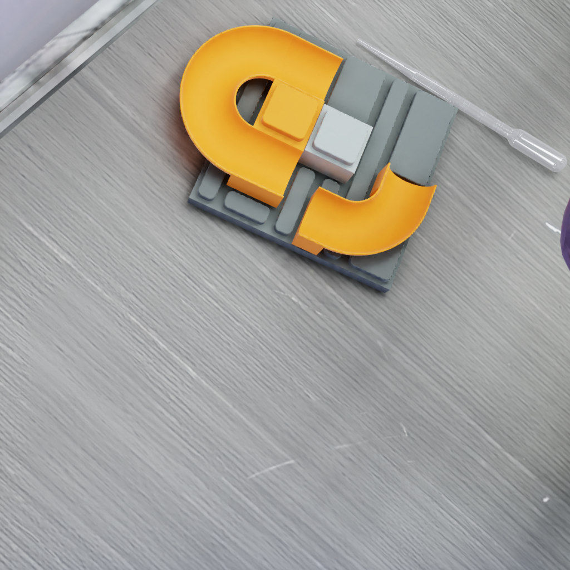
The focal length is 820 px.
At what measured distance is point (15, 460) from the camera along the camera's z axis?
1.396 feet

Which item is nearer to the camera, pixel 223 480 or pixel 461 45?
pixel 223 480

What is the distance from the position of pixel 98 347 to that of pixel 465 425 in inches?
8.53

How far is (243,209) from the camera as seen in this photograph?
1.523 feet

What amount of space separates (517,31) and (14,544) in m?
0.440

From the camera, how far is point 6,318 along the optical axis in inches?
17.28

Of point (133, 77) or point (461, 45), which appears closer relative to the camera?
point (133, 77)

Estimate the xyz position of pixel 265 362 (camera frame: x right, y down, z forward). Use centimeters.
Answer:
(-1.1, 4.4, 46.4)

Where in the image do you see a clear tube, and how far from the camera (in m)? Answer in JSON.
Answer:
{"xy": [555, 157], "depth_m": 0.516}

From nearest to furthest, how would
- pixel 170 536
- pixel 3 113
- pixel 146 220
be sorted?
pixel 170 536 → pixel 146 220 → pixel 3 113

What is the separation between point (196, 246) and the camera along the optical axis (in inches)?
18.46

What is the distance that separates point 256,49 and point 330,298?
0.153 metres

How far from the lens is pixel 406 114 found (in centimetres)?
50.2

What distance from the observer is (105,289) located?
1.487 ft

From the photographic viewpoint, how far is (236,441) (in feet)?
1.481

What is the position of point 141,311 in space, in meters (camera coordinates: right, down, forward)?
(-0.080, 0.015, 0.455)

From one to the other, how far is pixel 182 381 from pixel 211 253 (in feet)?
0.247

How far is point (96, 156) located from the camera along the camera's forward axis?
0.467m
